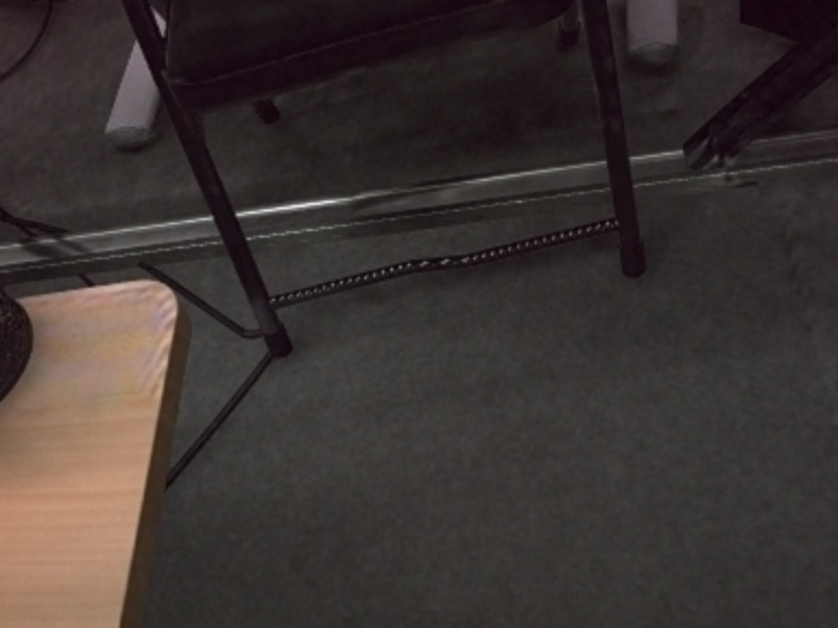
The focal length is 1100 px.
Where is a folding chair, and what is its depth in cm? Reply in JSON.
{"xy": [289, 46], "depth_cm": 97.5}
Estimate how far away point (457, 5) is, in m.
0.957
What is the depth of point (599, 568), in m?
1.046
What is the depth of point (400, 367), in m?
1.240
